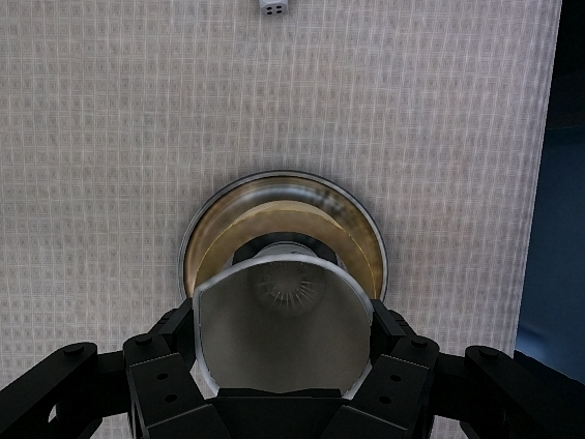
Between the spot at (362, 414) and the spot at (82, 12), the lens is nearest to the spot at (362, 414).
The spot at (483, 162) lies at roughly 221 mm from the camera.
In the comparison between the spot at (21, 343) and the spot at (362, 279), the closer to the camera is the spot at (362, 279).
In the real scene, the spot at (362, 414) and the spot at (21, 343) are separated by 274 mm, point to point.
Between the spot at (483, 162) and the spot at (513, 8), the distance is 95 mm.
Measured from the camera, the spot at (513, 8) is 208 mm away.
From the viewpoint of this photo, the spot at (20, 111) is 211 mm away.
